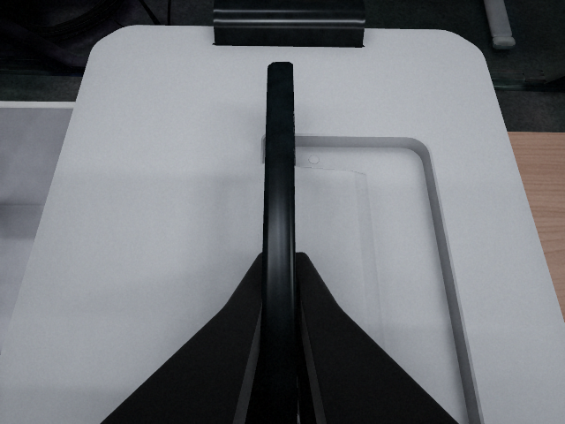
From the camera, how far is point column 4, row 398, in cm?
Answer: Its depth is about 11.3 cm.
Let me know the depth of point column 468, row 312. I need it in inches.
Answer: It's about 4.9 in away.
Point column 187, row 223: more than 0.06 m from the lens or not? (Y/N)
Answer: Y
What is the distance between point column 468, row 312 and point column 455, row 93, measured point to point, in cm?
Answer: Looks like 9.1 cm.
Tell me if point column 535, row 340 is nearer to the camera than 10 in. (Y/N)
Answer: Y
